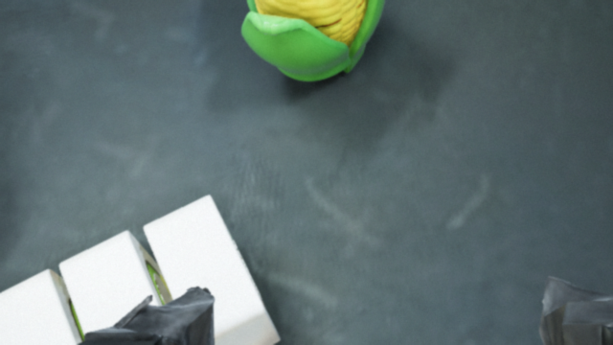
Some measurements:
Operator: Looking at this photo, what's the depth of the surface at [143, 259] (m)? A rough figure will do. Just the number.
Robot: 0.19
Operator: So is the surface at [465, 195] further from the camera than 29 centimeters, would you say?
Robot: no
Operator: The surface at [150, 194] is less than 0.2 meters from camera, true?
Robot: no
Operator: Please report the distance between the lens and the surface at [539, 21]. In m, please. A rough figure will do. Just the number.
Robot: 0.26
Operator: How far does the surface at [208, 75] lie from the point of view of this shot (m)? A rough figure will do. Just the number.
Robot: 0.26
